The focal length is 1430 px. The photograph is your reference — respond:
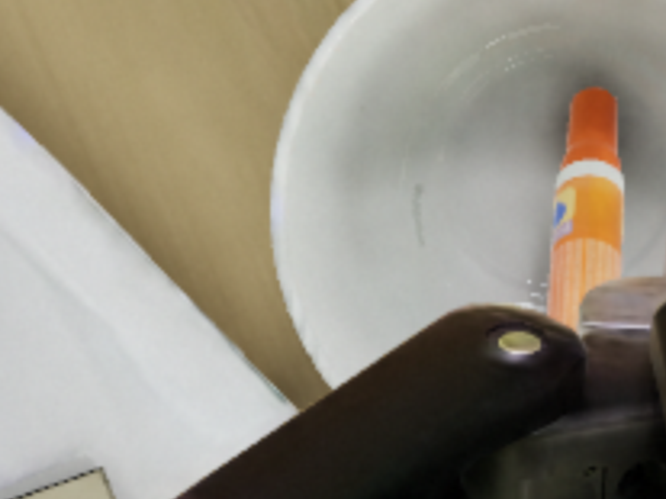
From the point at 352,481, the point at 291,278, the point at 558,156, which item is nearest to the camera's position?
the point at 352,481

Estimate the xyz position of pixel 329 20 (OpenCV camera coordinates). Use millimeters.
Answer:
(-1, -58, 369)

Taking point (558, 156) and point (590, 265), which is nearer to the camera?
point (590, 265)

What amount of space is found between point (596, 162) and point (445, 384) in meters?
0.223

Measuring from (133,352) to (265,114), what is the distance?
0.070 metres

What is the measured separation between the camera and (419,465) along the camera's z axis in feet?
0.350

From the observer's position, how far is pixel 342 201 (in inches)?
13.53

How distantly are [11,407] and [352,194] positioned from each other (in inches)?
3.86

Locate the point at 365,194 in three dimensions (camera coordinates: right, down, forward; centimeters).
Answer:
(0.8, -1.3, 35.4)

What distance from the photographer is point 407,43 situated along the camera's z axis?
0.344 m

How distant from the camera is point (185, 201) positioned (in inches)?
15.02

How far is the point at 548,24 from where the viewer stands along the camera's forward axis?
352 millimetres

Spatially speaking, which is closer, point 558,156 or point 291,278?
point 291,278

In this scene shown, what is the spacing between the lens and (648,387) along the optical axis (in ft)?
0.406

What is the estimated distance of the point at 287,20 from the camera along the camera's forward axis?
370 mm

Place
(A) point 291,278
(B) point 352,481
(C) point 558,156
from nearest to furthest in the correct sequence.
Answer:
(B) point 352,481, (A) point 291,278, (C) point 558,156

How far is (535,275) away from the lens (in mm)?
366

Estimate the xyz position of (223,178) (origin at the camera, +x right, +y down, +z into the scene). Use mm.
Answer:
(-28, -18, 379)

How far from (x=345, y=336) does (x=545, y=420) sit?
19.5 centimetres

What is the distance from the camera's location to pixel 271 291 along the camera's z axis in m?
0.382

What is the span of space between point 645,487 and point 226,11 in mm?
264

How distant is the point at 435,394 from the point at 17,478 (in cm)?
26.6
